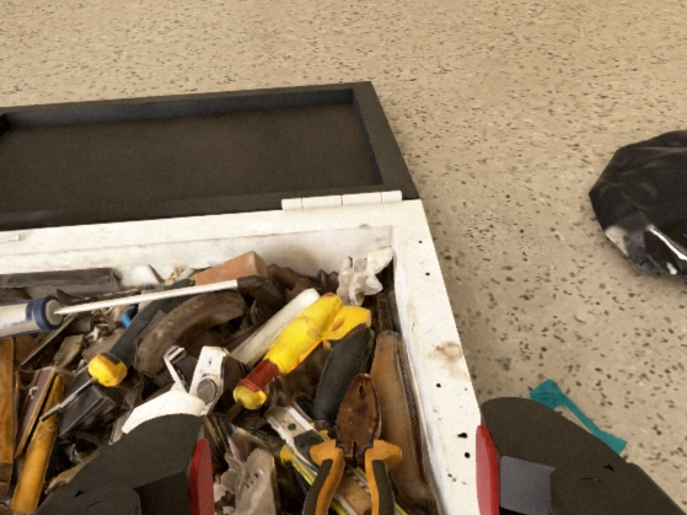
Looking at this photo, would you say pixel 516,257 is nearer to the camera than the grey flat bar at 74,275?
nope

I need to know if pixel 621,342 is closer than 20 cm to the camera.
nope

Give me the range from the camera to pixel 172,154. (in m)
0.555 m

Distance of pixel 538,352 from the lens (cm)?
41.9 cm

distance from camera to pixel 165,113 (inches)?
25.7 in

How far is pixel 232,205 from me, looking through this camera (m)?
0.414 m

